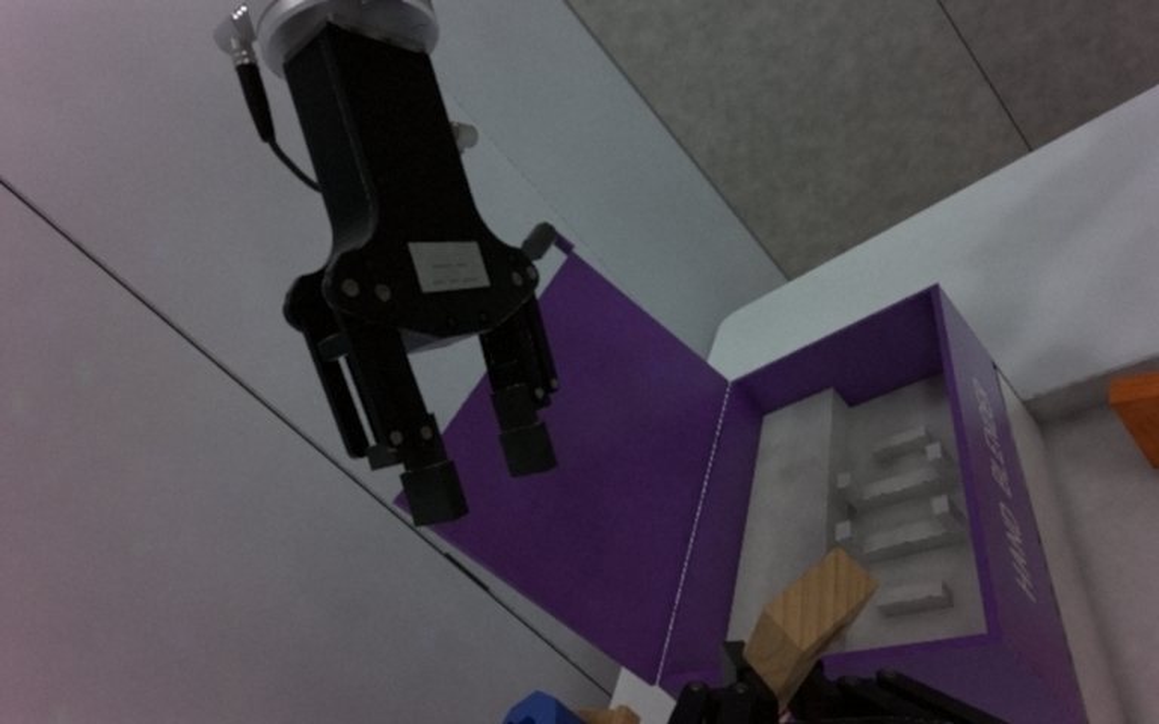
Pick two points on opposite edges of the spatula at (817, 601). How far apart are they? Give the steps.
Real size ≈ 3.4 cm
Endpoints: (763, 679), (849, 556)
Size in the image = sqrt((849 - 763)^2 + (679 - 556)^2) = 150 px
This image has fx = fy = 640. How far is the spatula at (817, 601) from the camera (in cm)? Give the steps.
Distance = focal length * real size / size in the image = 640 * 3.4 / 150 = 14.5 cm
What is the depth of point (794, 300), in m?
0.743
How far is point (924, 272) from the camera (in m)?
0.595
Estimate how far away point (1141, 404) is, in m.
0.290
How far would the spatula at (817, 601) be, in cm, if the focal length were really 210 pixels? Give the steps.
Distance = focal length * real size / size in the image = 210 * 3.4 / 150 = 4.8 cm
